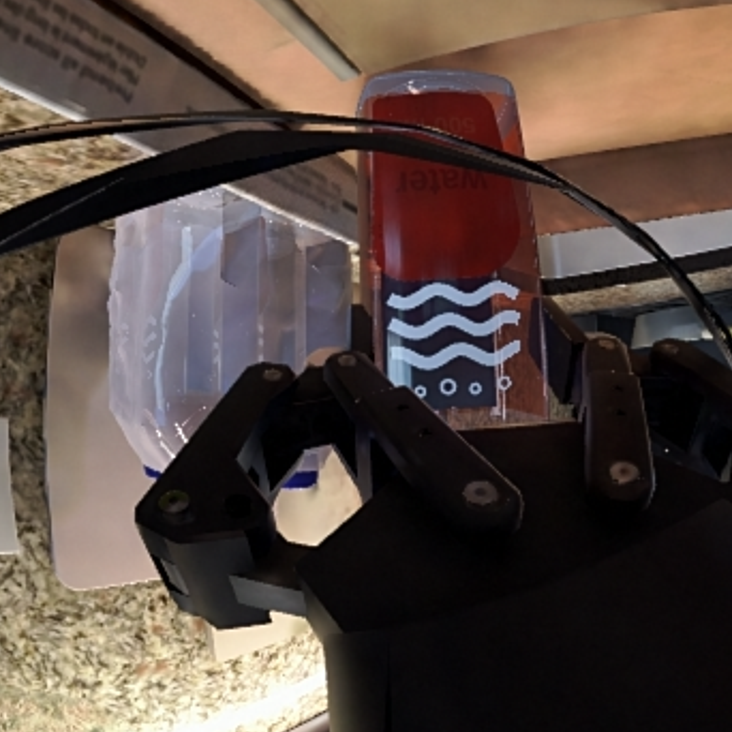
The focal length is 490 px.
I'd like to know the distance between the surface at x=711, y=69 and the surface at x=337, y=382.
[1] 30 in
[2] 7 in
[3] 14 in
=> 2
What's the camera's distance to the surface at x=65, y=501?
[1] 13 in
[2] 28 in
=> 1
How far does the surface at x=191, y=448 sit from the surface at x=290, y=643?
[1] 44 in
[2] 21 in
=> 2
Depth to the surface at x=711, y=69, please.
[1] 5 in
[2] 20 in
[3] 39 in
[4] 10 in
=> 1
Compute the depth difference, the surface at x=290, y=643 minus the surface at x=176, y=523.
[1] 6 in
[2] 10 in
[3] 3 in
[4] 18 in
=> 4
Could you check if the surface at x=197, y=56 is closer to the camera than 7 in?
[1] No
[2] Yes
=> 2
